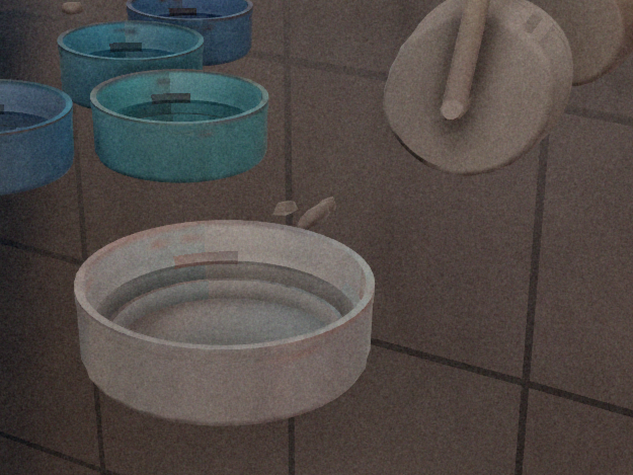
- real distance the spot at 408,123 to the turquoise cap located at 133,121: 5.1 cm
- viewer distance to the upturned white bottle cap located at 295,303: 19.1 cm
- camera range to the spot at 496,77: 24.0 cm
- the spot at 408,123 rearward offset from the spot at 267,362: 8.6 cm
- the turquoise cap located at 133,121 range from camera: 23.3 cm
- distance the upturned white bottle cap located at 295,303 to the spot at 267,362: 3.2 cm
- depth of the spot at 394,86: 24.6 cm
